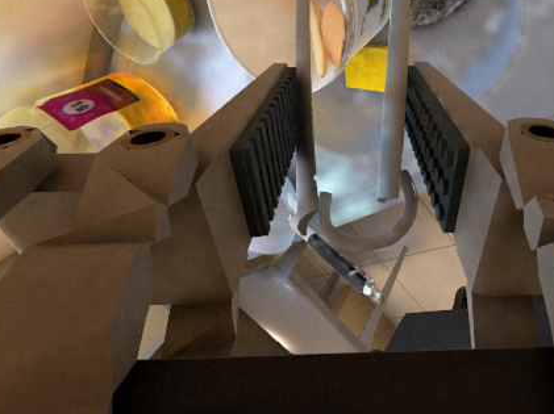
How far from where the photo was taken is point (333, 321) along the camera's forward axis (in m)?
1.555

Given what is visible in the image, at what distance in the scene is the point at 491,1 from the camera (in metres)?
0.332

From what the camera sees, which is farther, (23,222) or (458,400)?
(23,222)

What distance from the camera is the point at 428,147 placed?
60 millimetres

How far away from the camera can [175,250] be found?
0.051 m

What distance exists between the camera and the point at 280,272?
58.98 inches

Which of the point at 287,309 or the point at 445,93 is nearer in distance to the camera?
the point at 445,93

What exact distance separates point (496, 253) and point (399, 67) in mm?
62

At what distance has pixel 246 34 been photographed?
0.434m

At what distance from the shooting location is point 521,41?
0.257m

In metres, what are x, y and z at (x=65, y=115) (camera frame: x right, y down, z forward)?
(-0.303, -0.155, 0.596)

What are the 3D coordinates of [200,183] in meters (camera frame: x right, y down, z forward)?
(-0.008, -0.004, 0.045)

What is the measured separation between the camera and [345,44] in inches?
12.34

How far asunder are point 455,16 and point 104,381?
52.3 centimetres

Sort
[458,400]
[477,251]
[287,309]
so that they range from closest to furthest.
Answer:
[458,400] < [477,251] < [287,309]

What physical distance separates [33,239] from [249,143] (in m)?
0.030

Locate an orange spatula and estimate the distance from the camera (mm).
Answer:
(330, 21), 309 mm

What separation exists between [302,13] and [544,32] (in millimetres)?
320
